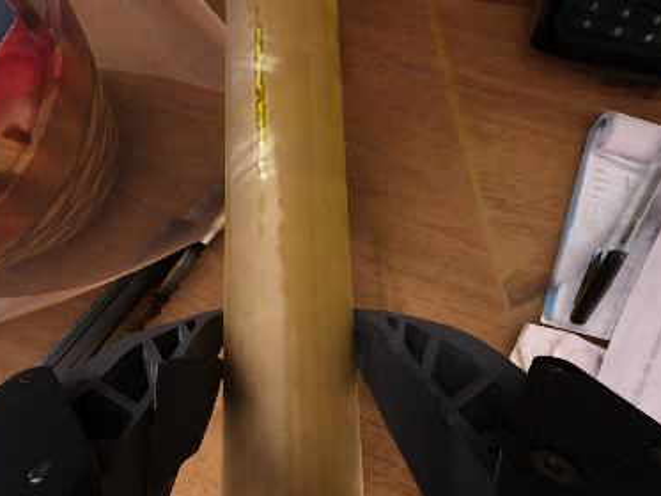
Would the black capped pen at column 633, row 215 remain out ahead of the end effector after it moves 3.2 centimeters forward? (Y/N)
Y
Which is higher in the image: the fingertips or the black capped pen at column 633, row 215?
The black capped pen at column 633, row 215 is higher in the image.
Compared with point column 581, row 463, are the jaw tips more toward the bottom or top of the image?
The jaw tips are closer to the top edge than point column 581, row 463.
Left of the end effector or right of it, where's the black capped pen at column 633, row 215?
The black capped pen at column 633, row 215? right.
